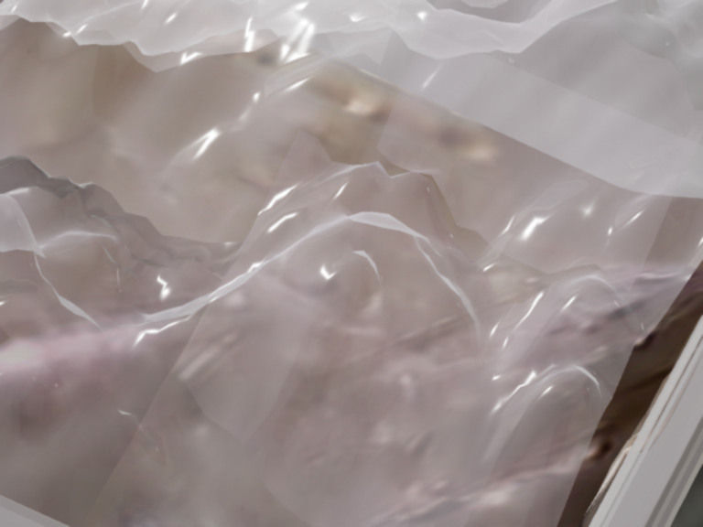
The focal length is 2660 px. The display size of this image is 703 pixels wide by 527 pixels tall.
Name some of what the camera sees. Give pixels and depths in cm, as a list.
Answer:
- translucent bag (362,396): 56.9 cm

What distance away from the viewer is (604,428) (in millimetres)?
601

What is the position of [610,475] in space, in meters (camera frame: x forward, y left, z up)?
(0.510, -0.050, -0.041)

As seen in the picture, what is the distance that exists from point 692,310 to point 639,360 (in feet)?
0.060

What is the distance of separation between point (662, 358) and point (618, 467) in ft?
0.337

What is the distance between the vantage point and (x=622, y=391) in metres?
0.606

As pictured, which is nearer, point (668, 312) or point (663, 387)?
point (663, 387)

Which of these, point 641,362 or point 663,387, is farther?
point 641,362

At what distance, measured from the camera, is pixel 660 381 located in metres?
0.603

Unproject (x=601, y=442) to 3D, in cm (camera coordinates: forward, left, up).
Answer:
(59.8, -5.6, -4.0)

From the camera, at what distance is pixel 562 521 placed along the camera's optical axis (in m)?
0.589

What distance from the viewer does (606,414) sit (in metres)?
0.603

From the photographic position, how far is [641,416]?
59.9 centimetres

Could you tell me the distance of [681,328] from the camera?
0.613 m

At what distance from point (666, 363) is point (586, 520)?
0.329 feet

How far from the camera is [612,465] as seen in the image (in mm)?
516

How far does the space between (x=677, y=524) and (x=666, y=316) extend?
0.049 m
